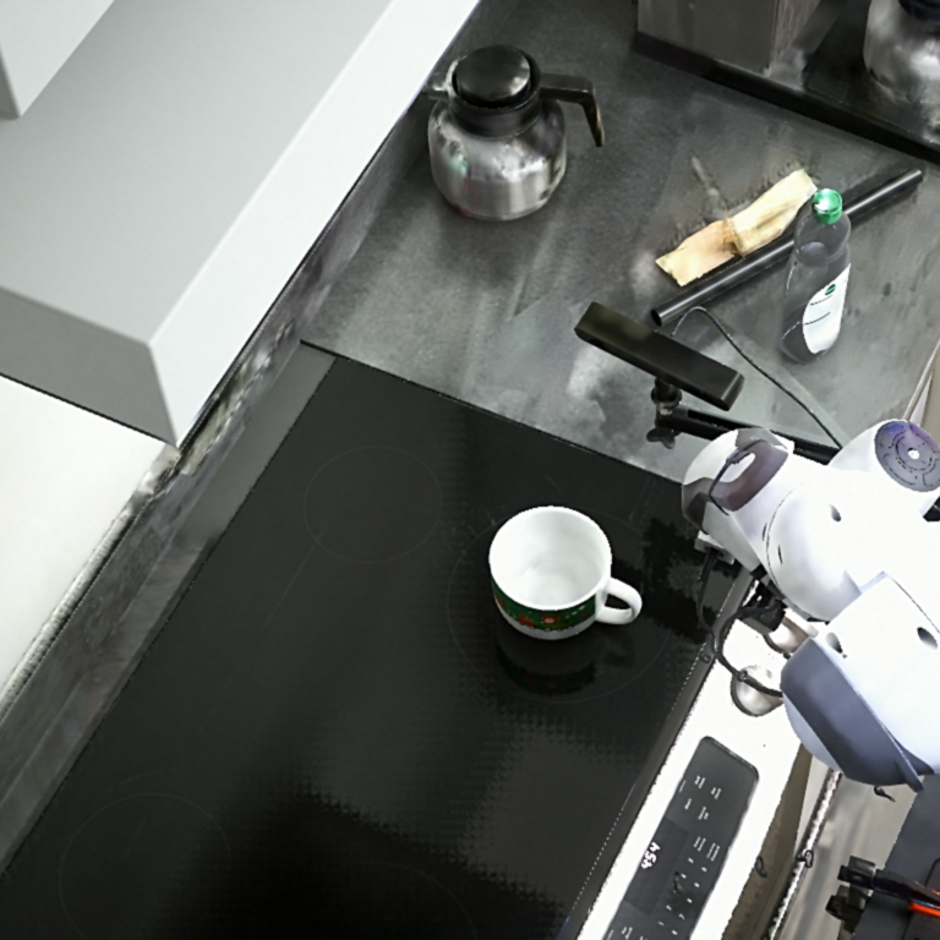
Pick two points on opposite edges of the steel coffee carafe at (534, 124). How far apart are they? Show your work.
Actual size ≈ 19.5 cm
Edge pixels: (429, 146), (599, 112)
Size in the image = √((599 - 429)² + (146 - 112)²) = 173 px
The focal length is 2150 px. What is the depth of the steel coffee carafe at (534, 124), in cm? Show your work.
Distance from the camera = focal length · actual size / size in the image = 2150 · 19.5 / 173 = 242.3 cm
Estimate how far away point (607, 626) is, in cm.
219.4
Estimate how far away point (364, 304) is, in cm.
244.4
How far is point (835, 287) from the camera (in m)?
2.25
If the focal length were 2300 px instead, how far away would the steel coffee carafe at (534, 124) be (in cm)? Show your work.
Distance from the camera = focal length · actual size / size in the image = 2300 · 19.5 / 173 = 259.2 cm
